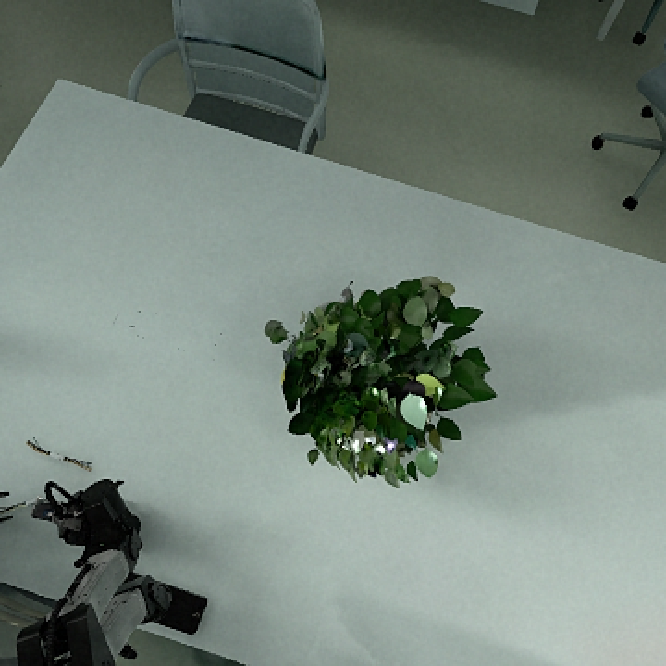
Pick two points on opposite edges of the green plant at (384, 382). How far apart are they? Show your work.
Physical size: about 39.6 cm
Endpoints: (285, 396), (490, 369)
Size in pixels = sqrt((490 - 285)^2 + (396 - 369)^2) = 207 px
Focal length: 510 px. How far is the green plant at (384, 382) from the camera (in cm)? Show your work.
Distance from the camera = focal length * physical size / size in pixels = 510 * 39.6 / 207 = 97.6 cm
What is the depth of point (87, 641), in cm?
68.5
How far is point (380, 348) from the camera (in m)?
0.961
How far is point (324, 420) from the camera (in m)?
0.957
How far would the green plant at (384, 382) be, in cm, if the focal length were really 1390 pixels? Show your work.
Distance from the camera = focal length * physical size / size in pixels = 1390 * 39.6 / 207 = 265.9 cm
